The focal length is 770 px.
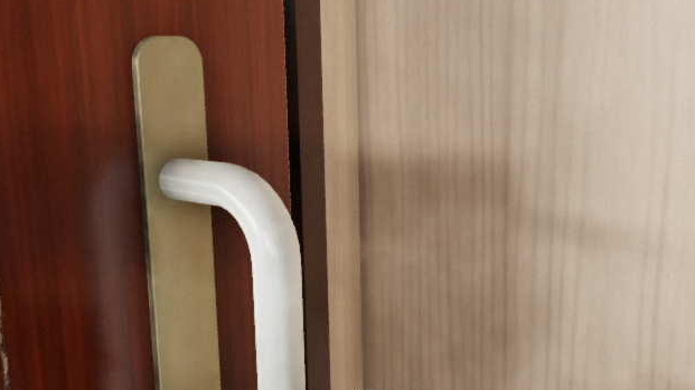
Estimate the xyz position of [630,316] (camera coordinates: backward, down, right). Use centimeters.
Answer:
(-24.2, 3.8, 8.9)

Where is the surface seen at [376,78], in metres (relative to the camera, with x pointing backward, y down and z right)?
(-0.301, -0.045, 0.011)

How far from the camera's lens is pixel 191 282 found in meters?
0.177

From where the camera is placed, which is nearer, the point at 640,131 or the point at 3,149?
the point at 3,149

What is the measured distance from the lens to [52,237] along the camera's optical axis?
0.153 metres

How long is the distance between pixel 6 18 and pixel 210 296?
0.075m

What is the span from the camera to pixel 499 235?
272mm

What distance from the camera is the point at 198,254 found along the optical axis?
0.177 meters

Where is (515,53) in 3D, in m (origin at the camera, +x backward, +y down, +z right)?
(-0.258, -0.047, 0.056)

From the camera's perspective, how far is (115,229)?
16.4 centimetres

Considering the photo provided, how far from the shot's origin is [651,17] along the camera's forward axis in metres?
0.226

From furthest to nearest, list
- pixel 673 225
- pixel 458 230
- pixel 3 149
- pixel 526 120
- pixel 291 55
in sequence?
pixel 458 230 > pixel 526 120 > pixel 673 225 > pixel 291 55 > pixel 3 149

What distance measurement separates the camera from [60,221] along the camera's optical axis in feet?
0.507

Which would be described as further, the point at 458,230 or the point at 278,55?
the point at 458,230

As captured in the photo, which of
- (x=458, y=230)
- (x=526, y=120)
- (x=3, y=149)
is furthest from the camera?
(x=458, y=230)

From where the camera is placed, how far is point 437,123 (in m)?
0.284

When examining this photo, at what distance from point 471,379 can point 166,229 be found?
16.0cm

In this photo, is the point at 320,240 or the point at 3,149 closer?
the point at 3,149

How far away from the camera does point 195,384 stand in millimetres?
180

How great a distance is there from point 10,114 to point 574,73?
0.169 metres

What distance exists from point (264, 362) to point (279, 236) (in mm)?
26

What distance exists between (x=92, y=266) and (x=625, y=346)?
0.551 feet

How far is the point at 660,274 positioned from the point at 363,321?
13.0 centimetres
